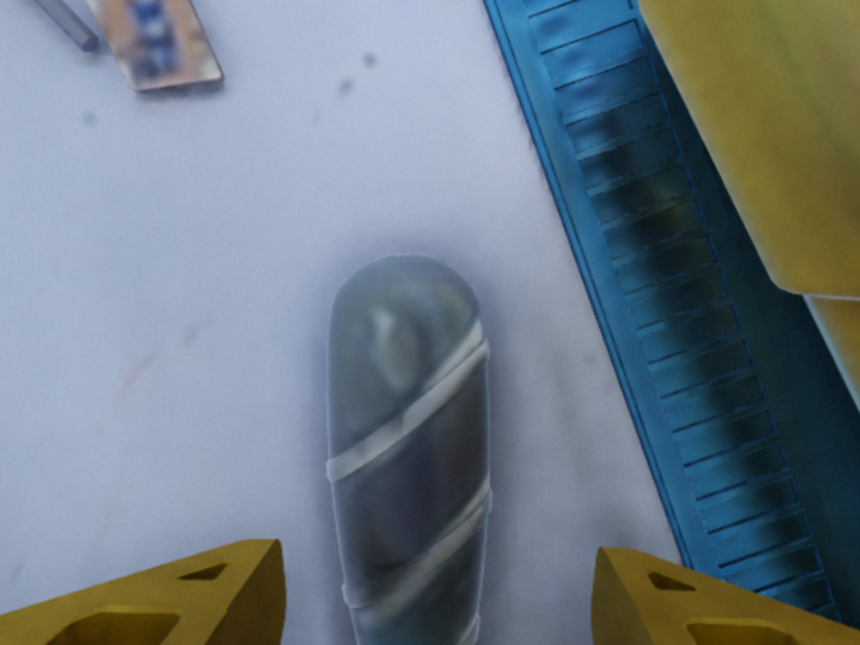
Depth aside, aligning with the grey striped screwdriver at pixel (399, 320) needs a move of 6 millimeters left and 33 millimeters up.
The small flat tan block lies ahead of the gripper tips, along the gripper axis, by 44 millimeters.
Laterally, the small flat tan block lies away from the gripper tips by 46 millimeters left.
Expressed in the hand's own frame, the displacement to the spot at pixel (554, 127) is 19 millimeters right, 56 millimeters up and 41 millimeters forward.
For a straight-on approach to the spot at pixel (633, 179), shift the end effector 32 millimeters right and 48 millimeters up.
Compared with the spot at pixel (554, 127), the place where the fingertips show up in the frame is lower.
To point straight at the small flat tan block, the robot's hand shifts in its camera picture up.
